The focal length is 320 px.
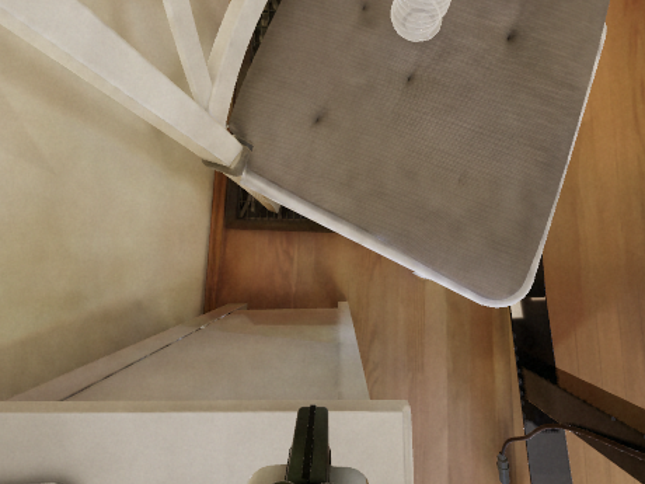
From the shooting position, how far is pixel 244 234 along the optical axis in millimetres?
880

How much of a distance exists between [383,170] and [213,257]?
62.1 centimetres

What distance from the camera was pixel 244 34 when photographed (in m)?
0.35

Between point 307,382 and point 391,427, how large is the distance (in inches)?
4.47

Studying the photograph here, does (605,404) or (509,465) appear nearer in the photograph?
(605,404)

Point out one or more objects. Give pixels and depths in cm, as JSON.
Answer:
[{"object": "grey seat cushion", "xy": [419, 131], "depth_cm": 37.5}]

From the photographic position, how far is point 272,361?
391mm

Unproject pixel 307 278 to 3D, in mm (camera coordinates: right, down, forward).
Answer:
(-35, 88, 867)

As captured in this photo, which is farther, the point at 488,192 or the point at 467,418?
the point at 467,418

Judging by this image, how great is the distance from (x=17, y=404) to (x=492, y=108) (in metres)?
0.52

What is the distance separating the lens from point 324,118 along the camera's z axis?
1.268 feet

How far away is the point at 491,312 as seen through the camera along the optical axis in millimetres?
837

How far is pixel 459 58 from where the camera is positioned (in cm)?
37.6

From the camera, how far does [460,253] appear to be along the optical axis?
14.53 inches

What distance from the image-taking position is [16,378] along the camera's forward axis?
372 millimetres

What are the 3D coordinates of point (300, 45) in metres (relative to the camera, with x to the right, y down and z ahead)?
(-0.027, -0.255, 0.392)

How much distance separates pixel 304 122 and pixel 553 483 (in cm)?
84.9

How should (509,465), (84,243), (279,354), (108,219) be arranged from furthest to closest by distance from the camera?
(509,465), (108,219), (84,243), (279,354)
